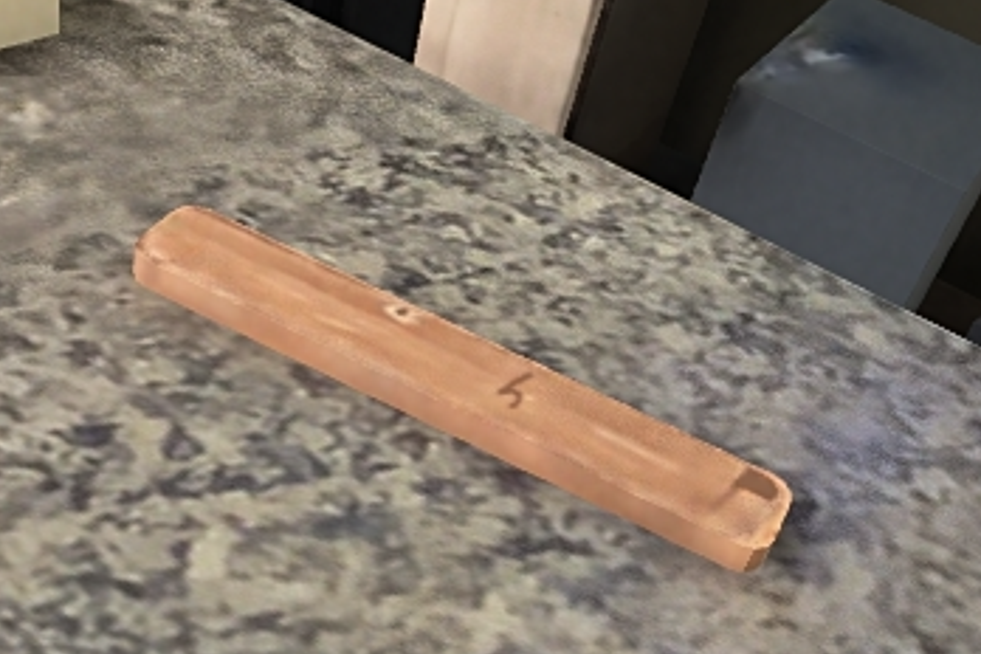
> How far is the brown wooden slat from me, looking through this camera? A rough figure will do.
24 centimeters
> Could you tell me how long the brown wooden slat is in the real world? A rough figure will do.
12 centimeters
